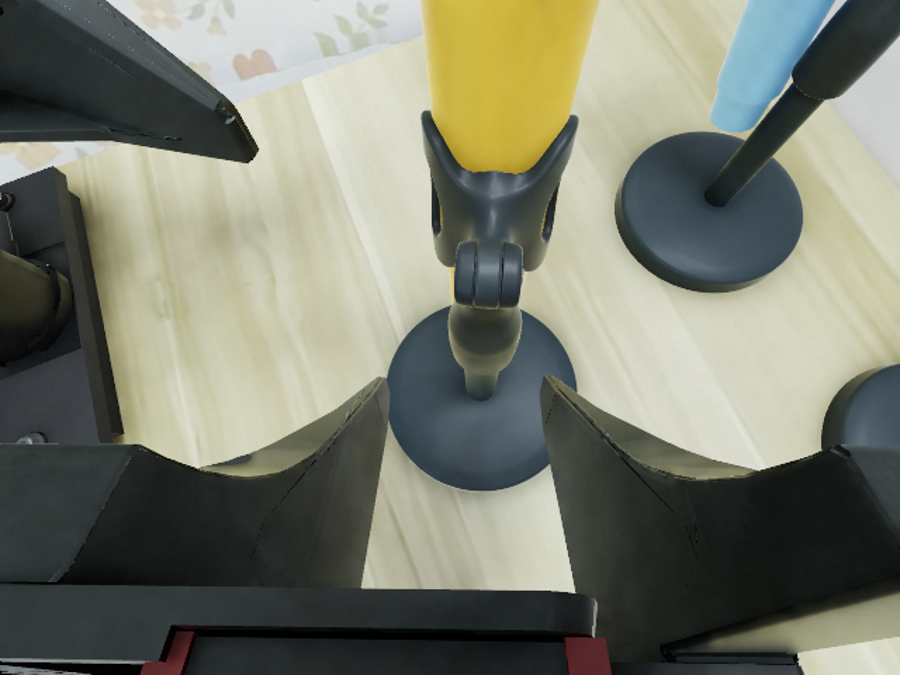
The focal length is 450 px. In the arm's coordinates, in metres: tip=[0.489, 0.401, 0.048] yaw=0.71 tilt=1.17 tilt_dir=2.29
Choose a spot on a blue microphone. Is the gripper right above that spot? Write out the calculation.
Blue microphone: pixel (746, 92)
Where the gripper would land: (468, 414)
Error right in the picture ≈ 0.135 m
Error up in the picture ≈ 0.144 m
Picture right, in the arm's axes = (cos(yaw), sin(yaw)) = (cos(0.71), sin(0.71)) = (0.758, 0.652)
Picture up, in the arm's axes = (-sin(yaw), cos(yaw)) = (-0.652, 0.758)
Move = error right × picture right + error up × picture up = 0.135 × (0.758, 0.652) + 0.144 × (-0.652, 0.758) = (0.008, 0.197) m
Goal = tip + move = (0.489, 0.401) + (0.008, 0.197) = (0.497, 0.598) m
Distance to move = √(0.008² + 0.197²) = 0.197 m
Lined up (within 0.02 m)? 0.197 ≥ 0.02, so no
